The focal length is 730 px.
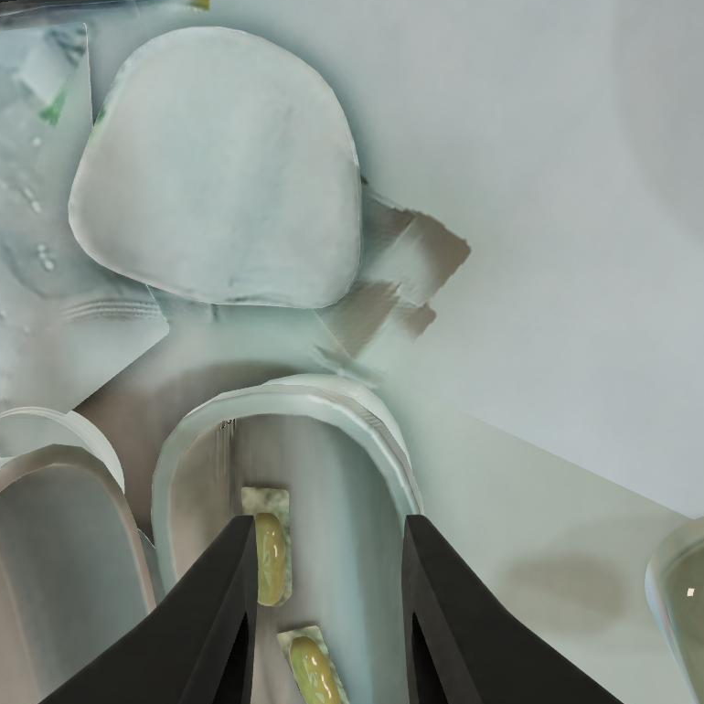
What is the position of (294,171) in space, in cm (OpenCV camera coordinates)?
(-1.3, -4.2, 17.1)

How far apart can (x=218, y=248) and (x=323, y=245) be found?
25 mm

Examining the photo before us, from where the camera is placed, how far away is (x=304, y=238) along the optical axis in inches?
6.98

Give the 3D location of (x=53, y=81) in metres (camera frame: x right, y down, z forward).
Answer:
(-0.077, -0.069, 0.190)

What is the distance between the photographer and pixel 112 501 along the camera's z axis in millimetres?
165

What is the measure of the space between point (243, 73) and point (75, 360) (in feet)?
0.30

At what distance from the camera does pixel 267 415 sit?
20.3cm

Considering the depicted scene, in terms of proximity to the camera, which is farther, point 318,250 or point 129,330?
point 129,330

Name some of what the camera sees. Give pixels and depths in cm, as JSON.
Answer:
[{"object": "yellow pill", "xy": [322, 670], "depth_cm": 21.2}]

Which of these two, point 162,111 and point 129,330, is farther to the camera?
point 129,330

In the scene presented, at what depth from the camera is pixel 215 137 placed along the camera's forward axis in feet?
0.55

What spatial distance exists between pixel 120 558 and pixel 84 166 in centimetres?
9.3

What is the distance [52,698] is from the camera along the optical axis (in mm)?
62

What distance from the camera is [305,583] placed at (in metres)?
0.21

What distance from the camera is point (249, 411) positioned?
163 mm

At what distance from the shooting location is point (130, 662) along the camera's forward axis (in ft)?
0.22

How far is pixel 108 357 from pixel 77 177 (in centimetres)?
5.2

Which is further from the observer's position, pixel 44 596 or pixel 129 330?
pixel 129 330
